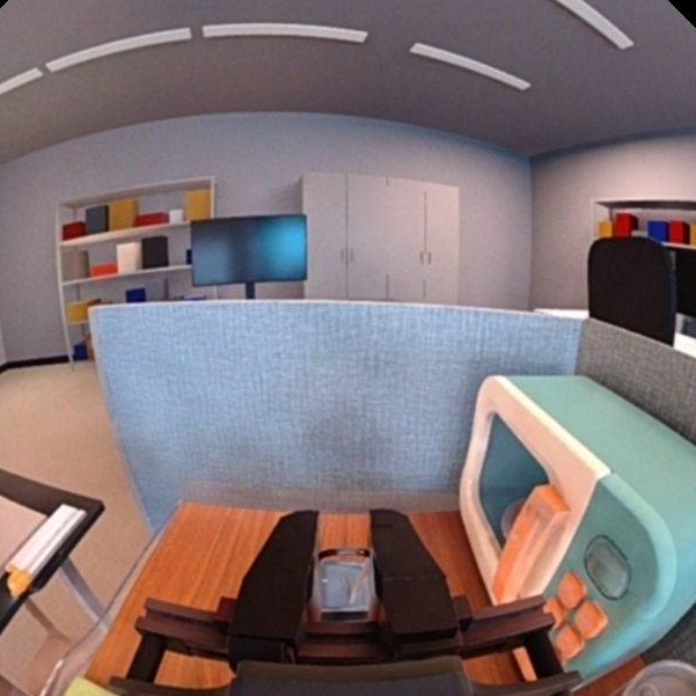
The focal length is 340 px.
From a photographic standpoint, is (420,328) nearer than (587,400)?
No

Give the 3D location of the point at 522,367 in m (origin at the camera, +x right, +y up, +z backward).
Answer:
(0.179, -0.018, -0.315)

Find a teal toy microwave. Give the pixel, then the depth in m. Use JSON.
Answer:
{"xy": [584, 495], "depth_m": 0.125}

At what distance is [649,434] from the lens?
0.145 meters

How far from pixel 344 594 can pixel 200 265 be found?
1.706 metres

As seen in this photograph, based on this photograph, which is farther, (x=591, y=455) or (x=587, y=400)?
(x=587, y=400)

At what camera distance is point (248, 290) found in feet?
5.575

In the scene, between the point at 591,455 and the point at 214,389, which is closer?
the point at 591,455

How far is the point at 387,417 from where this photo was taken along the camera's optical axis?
362 millimetres

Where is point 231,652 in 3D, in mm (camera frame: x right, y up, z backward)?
(-23, -59, -44)

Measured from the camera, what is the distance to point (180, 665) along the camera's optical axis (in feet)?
0.435

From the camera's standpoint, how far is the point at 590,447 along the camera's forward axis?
0.464 feet

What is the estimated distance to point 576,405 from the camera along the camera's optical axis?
192 mm

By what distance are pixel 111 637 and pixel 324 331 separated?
0.346m

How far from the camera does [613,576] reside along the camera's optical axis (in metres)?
0.090

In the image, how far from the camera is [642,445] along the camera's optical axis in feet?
0.444

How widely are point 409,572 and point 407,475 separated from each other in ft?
1.081

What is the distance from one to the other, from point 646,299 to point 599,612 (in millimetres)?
1031
